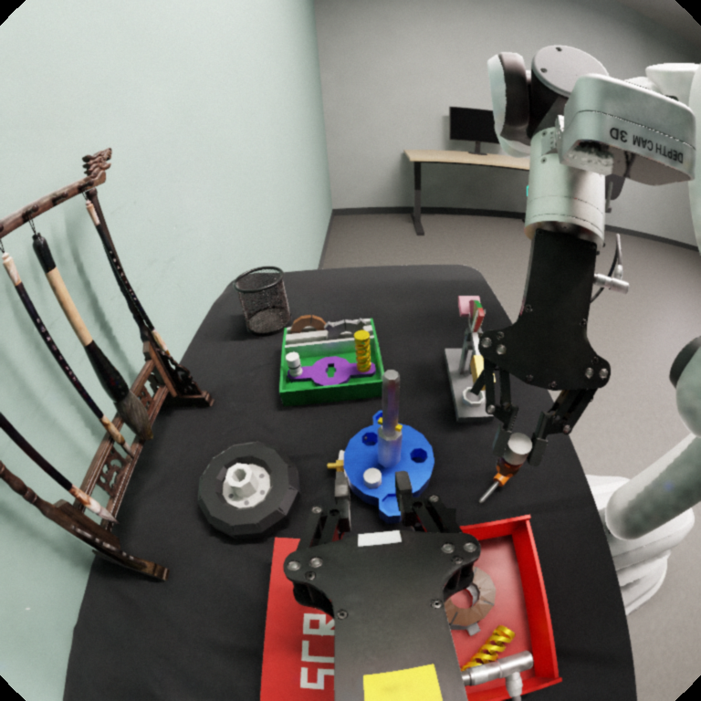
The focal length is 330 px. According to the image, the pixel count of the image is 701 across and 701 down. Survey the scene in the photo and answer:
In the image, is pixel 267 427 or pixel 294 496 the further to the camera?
pixel 267 427

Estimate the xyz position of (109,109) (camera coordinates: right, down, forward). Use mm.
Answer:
(-335, -336, 282)

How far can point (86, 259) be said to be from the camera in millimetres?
303

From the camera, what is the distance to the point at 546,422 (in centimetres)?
18.0

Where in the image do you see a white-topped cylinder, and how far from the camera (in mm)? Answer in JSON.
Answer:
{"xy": [524, 444], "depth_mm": 190}

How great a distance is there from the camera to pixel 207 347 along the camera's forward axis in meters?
0.559

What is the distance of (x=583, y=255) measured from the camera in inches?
6.43

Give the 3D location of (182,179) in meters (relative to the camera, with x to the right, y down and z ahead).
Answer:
(-0.321, -0.326, 0.513)

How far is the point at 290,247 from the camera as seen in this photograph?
1439mm

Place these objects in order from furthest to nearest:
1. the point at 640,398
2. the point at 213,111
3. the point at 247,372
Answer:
1. the point at 640,398
2. the point at 213,111
3. the point at 247,372

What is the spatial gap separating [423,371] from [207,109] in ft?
2.395

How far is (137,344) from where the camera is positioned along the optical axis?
0.417m

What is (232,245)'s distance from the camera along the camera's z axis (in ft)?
2.559

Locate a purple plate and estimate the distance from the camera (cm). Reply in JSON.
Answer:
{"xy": [337, 362], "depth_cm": 46.8}

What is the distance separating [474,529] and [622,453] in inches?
52.68

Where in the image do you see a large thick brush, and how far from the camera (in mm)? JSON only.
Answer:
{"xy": [139, 413], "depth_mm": 309}

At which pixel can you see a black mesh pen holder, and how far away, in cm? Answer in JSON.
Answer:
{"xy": [271, 328], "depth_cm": 57.5}

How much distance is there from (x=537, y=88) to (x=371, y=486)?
37.3cm

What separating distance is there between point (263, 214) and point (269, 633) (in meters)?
1.112

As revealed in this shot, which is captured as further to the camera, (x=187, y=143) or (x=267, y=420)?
(x=187, y=143)

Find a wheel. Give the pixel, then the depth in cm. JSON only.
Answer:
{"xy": [232, 491], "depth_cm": 32.3}

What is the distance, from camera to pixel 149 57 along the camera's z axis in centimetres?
31.9

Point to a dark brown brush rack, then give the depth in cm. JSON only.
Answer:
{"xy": [172, 389], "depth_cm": 41.9}
